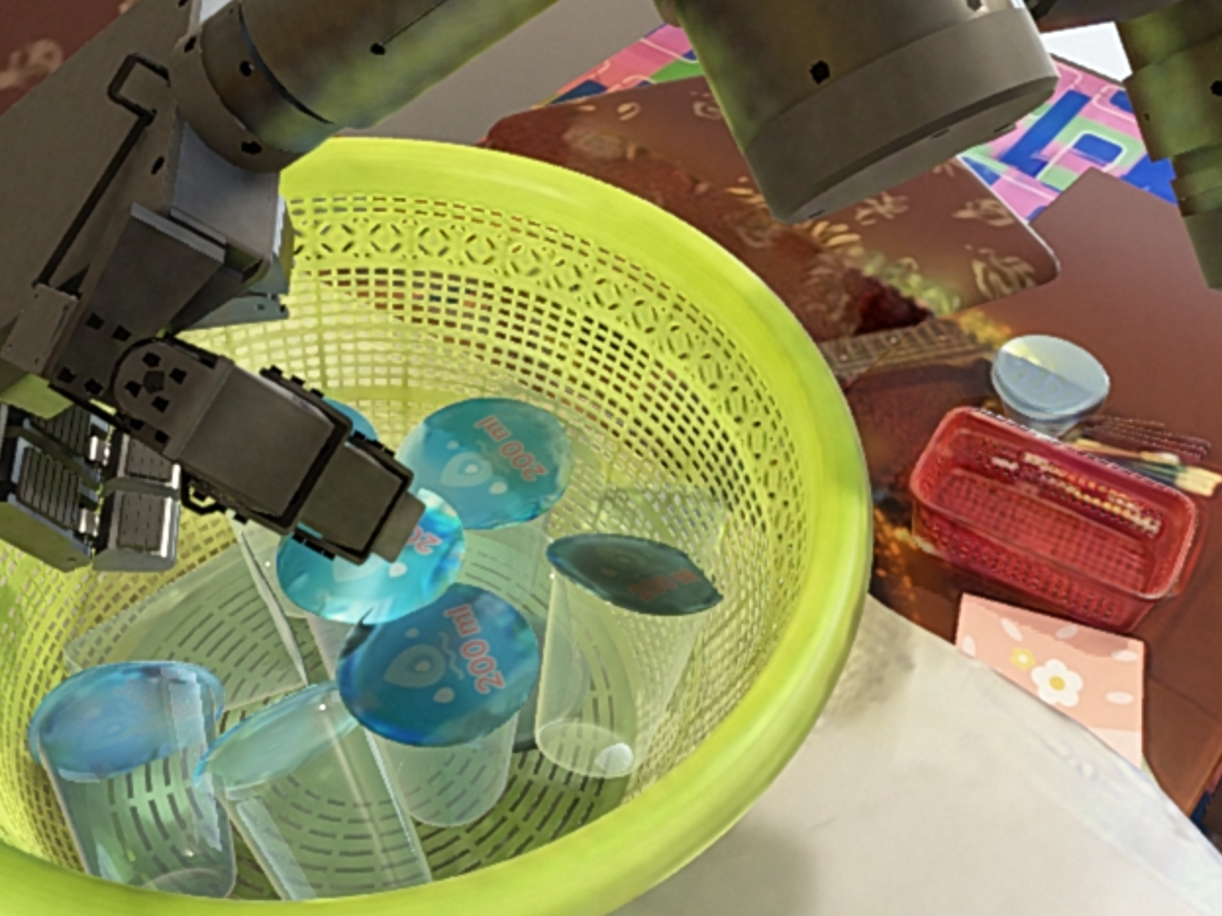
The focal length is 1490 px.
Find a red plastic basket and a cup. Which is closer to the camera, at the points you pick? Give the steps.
Red plastic basket: pixel (1122, 581), depth ≈ 127.5 cm
Cup: pixel (599, 707), depth ≈ 55.9 cm
Comparison: 55.9 < 127.5
Closer: cup
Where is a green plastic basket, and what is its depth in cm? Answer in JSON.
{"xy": [560, 893], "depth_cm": 39.0}
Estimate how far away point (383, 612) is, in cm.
55.0
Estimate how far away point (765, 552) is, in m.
0.546
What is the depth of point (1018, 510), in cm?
132.4
